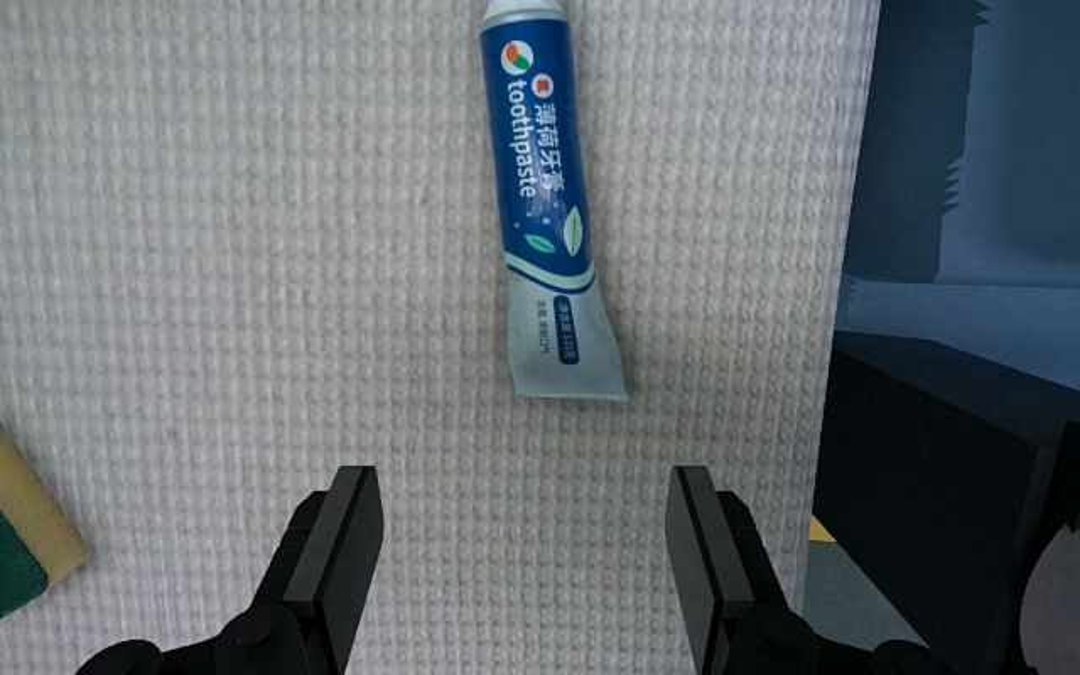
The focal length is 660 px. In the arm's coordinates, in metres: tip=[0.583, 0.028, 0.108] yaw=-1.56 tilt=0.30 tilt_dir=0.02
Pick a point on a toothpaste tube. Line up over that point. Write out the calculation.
Toothpaste tube: pixel (535, 169)
Spot straight below the gripper: (532, 357)
Offset right in the picture ≈ 0.001 m
Offset up in the picture ≈ 0.077 m
Picture right, in the arm's axes = (cos(yaw), sin(yaw)) = (cos(-1.56), sin(-1.56)) = (0.011, -1.000)
Picture up, in the arm's axes = (-sin(yaw), cos(yaw)) = (1.000, 0.011)
Move = offset right × picture right + offset up × picture up = 0.001 × (0.011, -1.000) + 0.077 × (1.000, 0.011) = (0.077, 0.000) m
Target = tip + move = (0.583, 0.028) + (0.077, 0.000) = (0.660, 0.028) m
Length of the move = √(0.077² + 0.000²) = 0.077 m
Lined up to begin with (within 0.02 m)? 0.077 ≥ 0.02, so no
